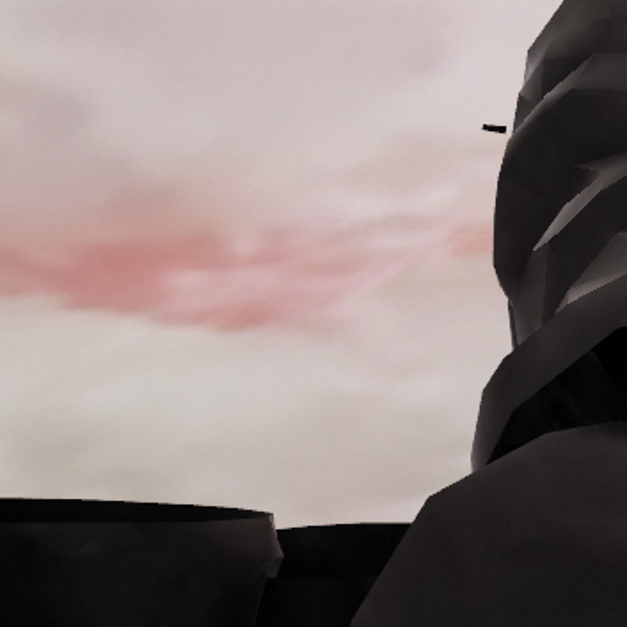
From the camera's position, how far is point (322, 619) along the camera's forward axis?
0.256 ft

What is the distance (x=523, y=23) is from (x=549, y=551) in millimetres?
132

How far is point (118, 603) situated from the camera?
72mm

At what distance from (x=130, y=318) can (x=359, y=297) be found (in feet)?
0.12

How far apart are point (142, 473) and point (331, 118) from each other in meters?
0.13

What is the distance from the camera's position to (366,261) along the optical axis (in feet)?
0.76

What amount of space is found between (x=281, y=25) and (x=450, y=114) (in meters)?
0.03

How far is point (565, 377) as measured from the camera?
0.276 ft

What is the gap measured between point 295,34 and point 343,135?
0.02 m

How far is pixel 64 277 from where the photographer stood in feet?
0.77

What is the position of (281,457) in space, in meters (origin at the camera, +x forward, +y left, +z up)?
(0.304, 0.006, -0.029)

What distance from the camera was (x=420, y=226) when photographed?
8.75 inches

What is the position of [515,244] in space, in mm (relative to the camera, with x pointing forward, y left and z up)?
(86, -12, 4)

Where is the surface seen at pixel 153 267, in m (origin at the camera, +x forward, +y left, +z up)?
(0.232, 0.024, 0.007)

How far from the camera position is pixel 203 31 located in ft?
0.59

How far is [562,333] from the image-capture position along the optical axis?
0.07 metres

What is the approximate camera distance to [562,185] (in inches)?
3.18
